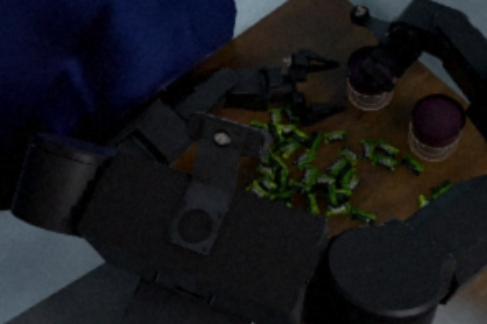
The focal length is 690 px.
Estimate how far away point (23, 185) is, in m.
0.848
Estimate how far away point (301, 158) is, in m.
1.350
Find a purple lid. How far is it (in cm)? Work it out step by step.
Location: (430, 112)
Opposite edges: (438, 94), (438, 147)
Span in pixels = 147 − 94 = 53 px
Real span ≈ 10.2 cm
Depth = focal length × real span / span in pixels = 690 × 10.2 / 53 = 132.8 cm
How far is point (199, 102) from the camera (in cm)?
129.0
